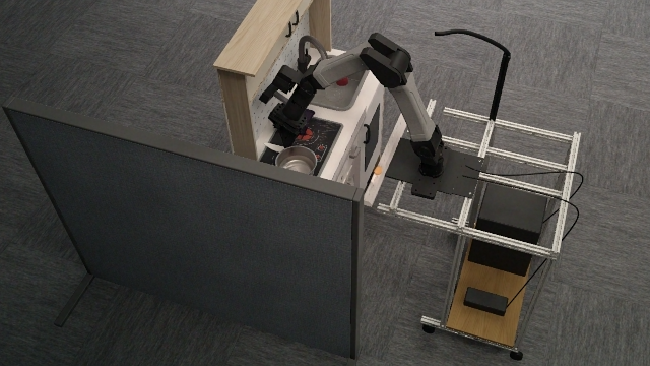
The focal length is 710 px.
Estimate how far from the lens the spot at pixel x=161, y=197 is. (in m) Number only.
2.0
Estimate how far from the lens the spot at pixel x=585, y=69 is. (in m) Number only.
3.3
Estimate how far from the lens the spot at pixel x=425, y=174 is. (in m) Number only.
2.0
